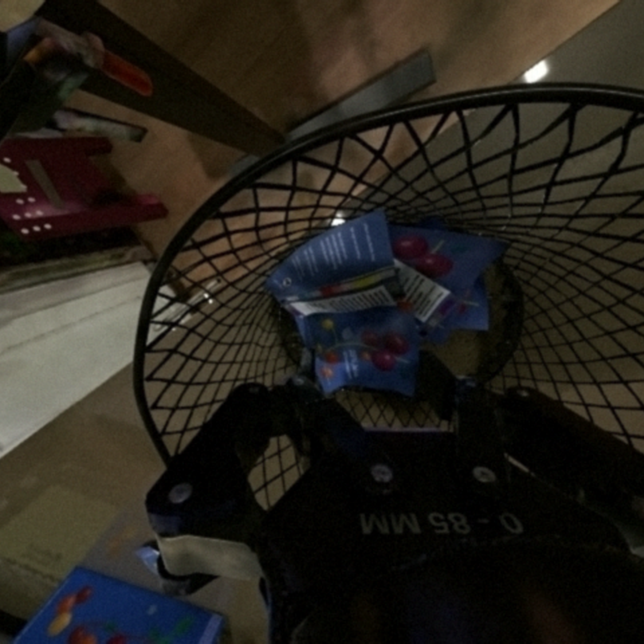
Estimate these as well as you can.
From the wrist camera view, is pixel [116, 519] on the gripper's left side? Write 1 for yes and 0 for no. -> 1
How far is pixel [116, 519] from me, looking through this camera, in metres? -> 0.358 m
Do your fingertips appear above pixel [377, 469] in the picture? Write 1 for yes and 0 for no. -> 1
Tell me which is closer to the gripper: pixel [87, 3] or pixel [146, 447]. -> pixel [146, 447]
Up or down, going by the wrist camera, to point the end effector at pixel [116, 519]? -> down
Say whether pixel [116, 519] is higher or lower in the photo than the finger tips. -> lower
